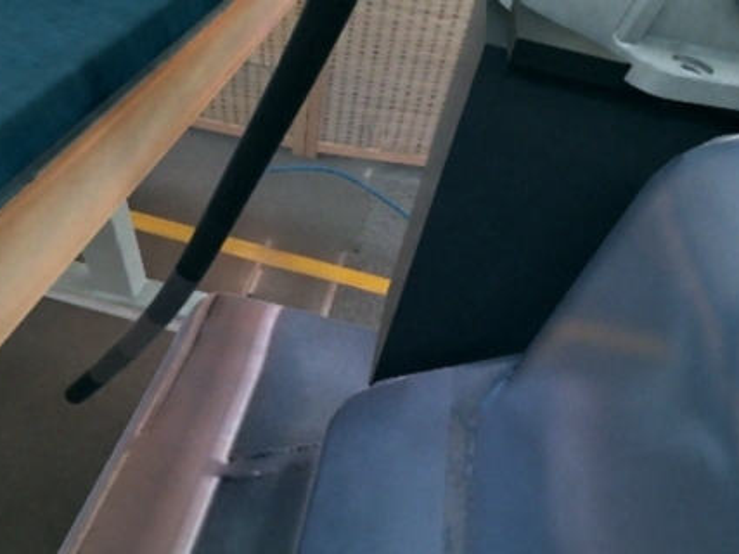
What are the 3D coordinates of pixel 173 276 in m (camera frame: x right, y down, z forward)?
(-0.086, 0.000, 0.213)

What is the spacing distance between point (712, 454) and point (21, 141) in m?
0.179

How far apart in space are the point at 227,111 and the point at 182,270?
124.1 cm

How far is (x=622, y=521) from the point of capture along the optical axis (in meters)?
0.115

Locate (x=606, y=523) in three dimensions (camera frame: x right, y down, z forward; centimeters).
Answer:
(5.8, 6.0, 12.1)

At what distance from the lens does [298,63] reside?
14.7 centimetres

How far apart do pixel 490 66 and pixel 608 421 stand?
0.531ft

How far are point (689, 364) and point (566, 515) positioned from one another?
61mm

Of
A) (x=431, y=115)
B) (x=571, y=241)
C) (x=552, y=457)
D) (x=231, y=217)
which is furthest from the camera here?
(x=431, y=115)

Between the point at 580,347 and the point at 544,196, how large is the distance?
130 mm

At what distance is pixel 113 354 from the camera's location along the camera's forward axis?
25.3 cm

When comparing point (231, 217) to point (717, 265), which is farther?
point (231, 217)

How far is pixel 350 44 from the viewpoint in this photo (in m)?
1.160

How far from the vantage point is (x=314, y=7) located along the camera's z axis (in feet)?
0.445

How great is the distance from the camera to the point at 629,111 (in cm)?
22.6

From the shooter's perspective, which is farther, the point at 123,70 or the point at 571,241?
the point at 571,241

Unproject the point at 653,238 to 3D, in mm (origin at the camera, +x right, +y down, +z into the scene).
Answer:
(75, -10, 131)

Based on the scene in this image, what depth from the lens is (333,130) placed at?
4.358 feet

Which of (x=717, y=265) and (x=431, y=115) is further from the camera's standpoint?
(x=431, y=115)

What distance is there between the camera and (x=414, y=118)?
51.42 inches

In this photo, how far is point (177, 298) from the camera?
0.721 feet

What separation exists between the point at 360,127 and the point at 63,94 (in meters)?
1.231

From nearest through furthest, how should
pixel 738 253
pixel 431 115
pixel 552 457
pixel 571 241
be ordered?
pixel 738 253 < pixel 552 457 < pixel 571 241 < pixel 431 115
